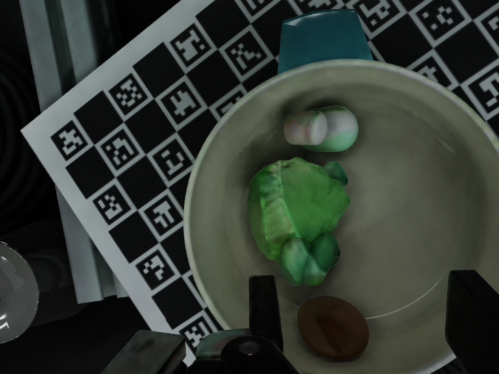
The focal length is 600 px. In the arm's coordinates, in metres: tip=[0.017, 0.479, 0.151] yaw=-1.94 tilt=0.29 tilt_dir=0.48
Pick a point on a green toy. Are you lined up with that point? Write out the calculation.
Green toy: at (278, 218)
Spot straight below the gripper: (366, 240)
Gap right in the image ~ -0.035 m
Gap up in the image ~ 0.014 m
Image right, in the arm's axes = (cos(yaw), sin(yaw)) = (cos(-1.94), sin(-1.94)) = (-0.361, -0.933)
Image up, in the arm's axes = (-sin(yaw), cos(yaw)) = (0.933, -0.361)
Move = gap right * image right + gap up * image up = -0.035 * (-0.361, -0.933) + 0.014 * (0.933, -0.361) = (0.026, 0.028) m
Target = tip + move = (0.017, 0.479) + (0.026, 0.028) = (0.043, 0.507) m
Length of the move = sqrt(0.026**2 + 0.028**2) = 0.038 m
Lined up (within 0.02 m)? 0.038 >= 0.02, so no
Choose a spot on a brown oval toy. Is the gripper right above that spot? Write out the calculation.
Brown oval toy: at (340, 341)
Spot straight below the gripper: (366, 240)
Gap right in the image ~ -0.011 m
Gap up in the image ~ -0.036 m
Image right, in the arm's axes = (cos(yaw), sin(yaw)) = (cos(-1.94), sin(-1.94)) = (-0.361, -0.933)
Image up, in the arm's axes = (-sin(yaw), cos(yaw)) = (0.933, -0.361)
Move = gap right * image right + gap up * image up = -0.011 * (-0.361, -0.933) + (-0.036) * (0.933, -0.361) = (-0.030, 0.023) m
Target = tip + move = (0.017, 0.479) + (-0.030, 0.023) = (-0.013, 0.502) m
Length of the move = sqrt((-0.030)**2 + 0.023**2) = 0.038 m
Lined up (within 0.02 m)? 0.038 >= 0.02, so no
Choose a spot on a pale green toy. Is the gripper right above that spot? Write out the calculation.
Pale green toy: at (312, 126)
Spot straight below the gripper: (366, 240)
Gap right in the image ~ -0.022 m
Gap up in the image ~ 0.053 m
Image right, in the arm's axes = (cos(yaw), sin(yaw)) = (cos(-1.94), sin(-1.94)) = (-0.361, -0.933)
Image up, in the arm's axes = (-sin(yaw), cos(yaw)) = (0.933, -0.361)
Move = gap right * image right + gap up * image up = -0.022 * (-0.361, -0.933) + 0.053 * (0.933, -0.361) = (0.057, 0.001) m
Target = tip + move = (0.017, 0.479) + (0.057, 0.001) = (0.074, 0.480) m
Length of the move = sqrt(0.057**2 + 0.001**2) = 0.057 m
Lined up (within 0.02 m)? 0.057 >= 0.02, so no
